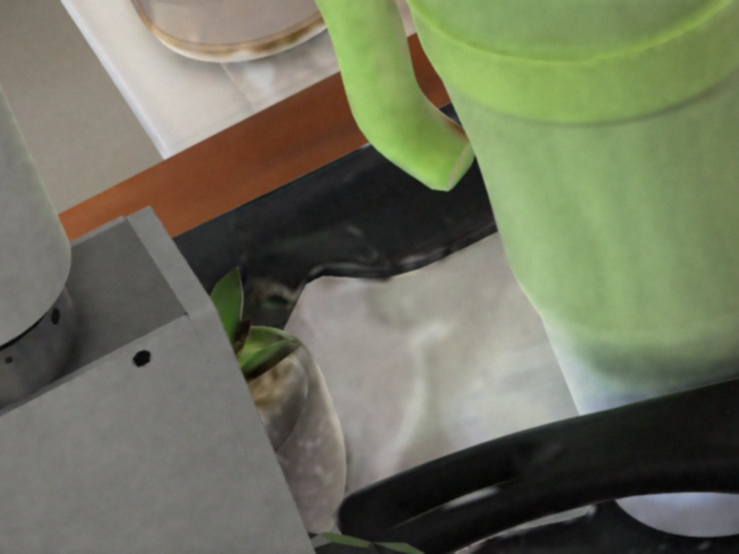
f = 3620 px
Determine whether the point at <483, 116> is positioned at a distance of less than 1800 millimetres from the camera. Return JSON. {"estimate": true}
Give the depth of the point at <150, 172> relative to the camera. In mm, please. Return JSON. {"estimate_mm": 1325}
I need to know which is nearer the camera, the point at <2, 157> or the point at <528, 535>. Return JSON. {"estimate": "point at <2, 157>"}
What's the distance to the point at <346, 458> from the camera position? In mm, please. Return JSON. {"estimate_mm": 1174}
What is the distance between the camera and the point at <0, 103>? In mm, please. Return JSON. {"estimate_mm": 733}
